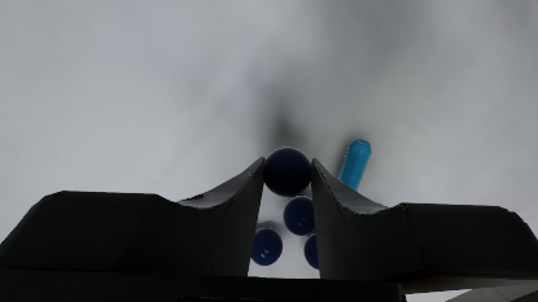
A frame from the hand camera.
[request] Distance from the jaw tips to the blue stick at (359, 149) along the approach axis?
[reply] 1.3 centimetres
